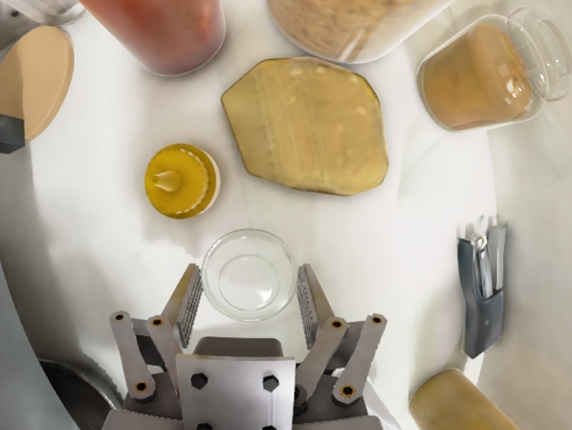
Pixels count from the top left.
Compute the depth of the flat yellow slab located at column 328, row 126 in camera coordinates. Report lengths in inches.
~7.7 in
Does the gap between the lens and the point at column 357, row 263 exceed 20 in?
No
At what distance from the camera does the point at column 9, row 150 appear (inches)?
~6.1 in
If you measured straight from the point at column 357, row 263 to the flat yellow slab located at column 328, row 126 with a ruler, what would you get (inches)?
~4.3 in
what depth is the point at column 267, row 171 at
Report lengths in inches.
~7.7 in
